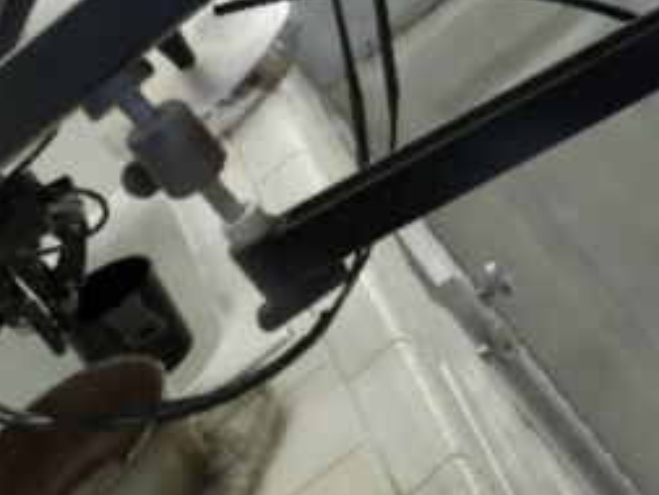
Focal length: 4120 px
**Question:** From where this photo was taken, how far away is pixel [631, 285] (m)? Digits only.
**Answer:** 3.29

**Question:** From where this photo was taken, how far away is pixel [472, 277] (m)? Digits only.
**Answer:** 3.29

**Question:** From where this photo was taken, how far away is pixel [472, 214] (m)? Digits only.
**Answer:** 3.25

